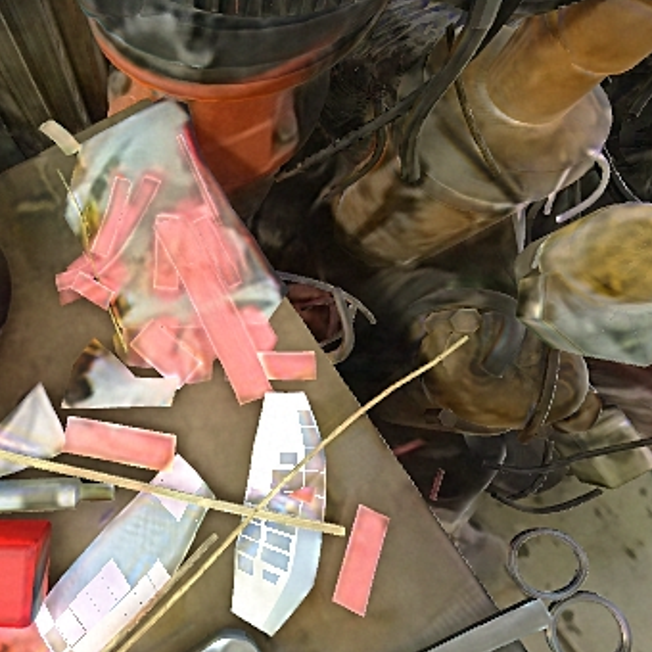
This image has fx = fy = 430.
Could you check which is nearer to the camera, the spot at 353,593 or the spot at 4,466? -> the spot at 4,466
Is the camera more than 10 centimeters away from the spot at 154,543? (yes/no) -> yes
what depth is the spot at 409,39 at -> about 36.7 centimeters
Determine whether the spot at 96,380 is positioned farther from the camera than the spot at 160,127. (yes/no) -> no
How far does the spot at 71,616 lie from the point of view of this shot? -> about 18.4 centimeters
